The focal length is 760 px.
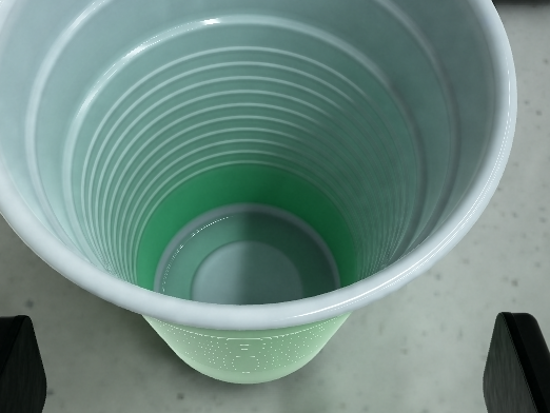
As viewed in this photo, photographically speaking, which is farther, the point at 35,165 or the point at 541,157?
the point at 541,157

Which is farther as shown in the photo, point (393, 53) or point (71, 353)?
point (71, 353)

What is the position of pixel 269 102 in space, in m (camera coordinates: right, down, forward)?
(-0.001, -0.027, 0.196)

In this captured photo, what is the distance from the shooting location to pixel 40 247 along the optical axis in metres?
0.111

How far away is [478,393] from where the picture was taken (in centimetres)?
22.1

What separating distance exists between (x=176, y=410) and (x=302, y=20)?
0.116 m

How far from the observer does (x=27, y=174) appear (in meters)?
0.133

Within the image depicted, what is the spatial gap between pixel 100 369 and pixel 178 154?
6.8 cm

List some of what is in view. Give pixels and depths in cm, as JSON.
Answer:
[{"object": "green plastic cup", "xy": [222, 48], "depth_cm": 17.9}]

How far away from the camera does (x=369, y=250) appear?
19.5 centimetres

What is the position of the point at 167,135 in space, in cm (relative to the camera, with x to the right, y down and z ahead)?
(-2.8, -1.8, 19.6)

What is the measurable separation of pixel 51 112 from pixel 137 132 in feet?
0.126

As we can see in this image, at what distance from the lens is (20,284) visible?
0.760 feet

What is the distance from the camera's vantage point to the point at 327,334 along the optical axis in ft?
0.577

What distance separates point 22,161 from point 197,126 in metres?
0.073

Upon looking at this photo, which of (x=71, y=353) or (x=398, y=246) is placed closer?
(x=398, y=246)

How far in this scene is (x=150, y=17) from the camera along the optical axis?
16.4 centimetres

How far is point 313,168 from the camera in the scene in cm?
21.2
